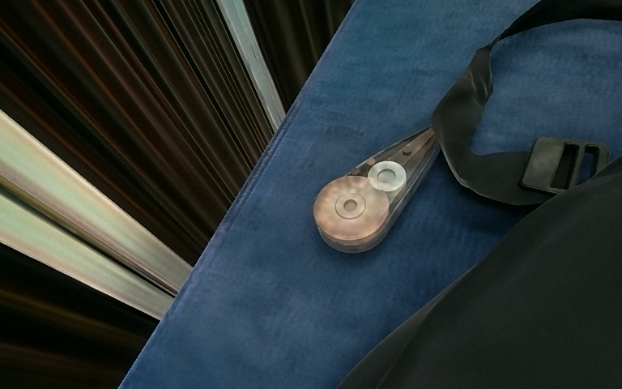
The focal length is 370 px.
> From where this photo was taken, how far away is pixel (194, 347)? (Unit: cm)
Somewhere near 16.2 cm.
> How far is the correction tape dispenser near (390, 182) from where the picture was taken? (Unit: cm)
It's about 16.8 cm away.
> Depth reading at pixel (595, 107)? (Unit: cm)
Its depth is about 18.6 cm.
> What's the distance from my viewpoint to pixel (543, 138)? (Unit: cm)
It's about 16.2 cm away.
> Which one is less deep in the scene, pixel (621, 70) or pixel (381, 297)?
pixel (381, 297)
